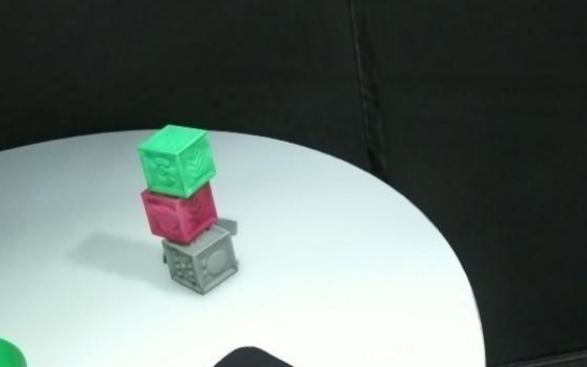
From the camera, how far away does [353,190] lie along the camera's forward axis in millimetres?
1137

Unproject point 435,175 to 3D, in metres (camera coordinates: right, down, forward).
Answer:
(0.247, -0.014, 1.612)

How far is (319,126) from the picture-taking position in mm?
1523

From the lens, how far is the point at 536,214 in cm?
167.8

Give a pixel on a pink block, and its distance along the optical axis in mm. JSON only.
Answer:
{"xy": [161, 217], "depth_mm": 995}

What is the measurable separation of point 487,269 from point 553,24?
484 mm

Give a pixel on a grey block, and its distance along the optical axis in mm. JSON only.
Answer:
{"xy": [198, 267], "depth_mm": 980}

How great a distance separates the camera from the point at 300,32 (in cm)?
143.6

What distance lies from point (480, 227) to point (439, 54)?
0.36m

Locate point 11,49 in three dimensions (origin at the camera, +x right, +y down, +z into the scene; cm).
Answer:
(-43.1, -20.5, 141.4)

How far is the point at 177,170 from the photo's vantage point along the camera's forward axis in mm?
955

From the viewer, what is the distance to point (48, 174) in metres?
1.29

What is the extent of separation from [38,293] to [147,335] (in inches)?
6.70

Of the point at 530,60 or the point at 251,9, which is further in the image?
the point at 530,60

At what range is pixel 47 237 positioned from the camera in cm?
115.0

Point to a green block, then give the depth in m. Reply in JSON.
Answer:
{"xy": [170, 163], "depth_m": 0.956}

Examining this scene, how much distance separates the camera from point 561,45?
1512mm

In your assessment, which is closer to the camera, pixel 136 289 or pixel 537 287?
pixel 136 289

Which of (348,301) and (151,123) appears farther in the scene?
(151,123)

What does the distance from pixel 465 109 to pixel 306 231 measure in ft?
1.90
